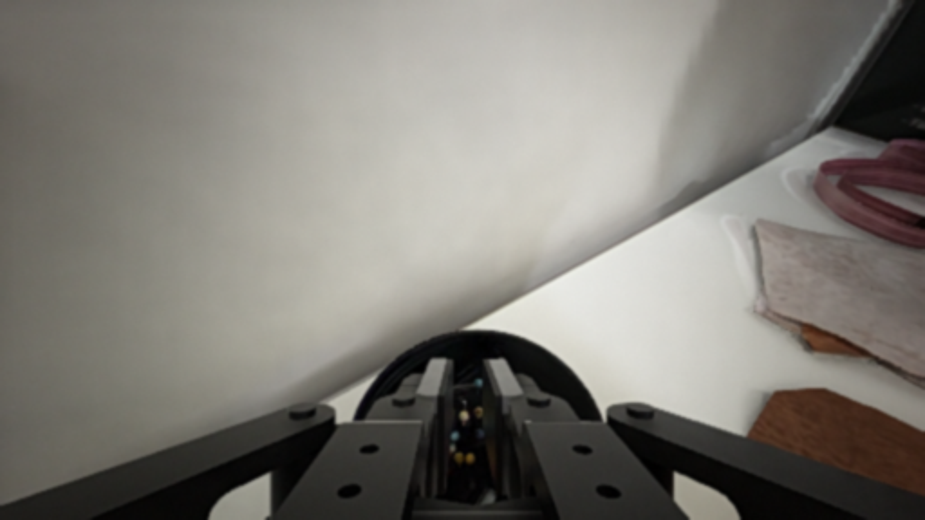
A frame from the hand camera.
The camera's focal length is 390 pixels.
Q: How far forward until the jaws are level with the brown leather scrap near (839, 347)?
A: Approximately 0.107 meters.
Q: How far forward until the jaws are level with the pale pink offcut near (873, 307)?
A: Roughly 0.124 meters.
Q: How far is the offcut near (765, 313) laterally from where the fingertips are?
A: Probably 0.190 meters right.
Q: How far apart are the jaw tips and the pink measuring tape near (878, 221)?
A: Approximately 0.378 meters.
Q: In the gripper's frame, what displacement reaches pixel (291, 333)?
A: The fingertips will meet pixel (291, 333) after a gripper-frame move of 0.074 meters left, 0.011 meters up and 0.048 meters forward.
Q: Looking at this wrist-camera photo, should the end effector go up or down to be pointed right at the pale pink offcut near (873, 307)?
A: Go up to aim at the pale pink offcut near (873, 307).
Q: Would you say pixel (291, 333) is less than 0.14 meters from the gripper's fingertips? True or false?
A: true
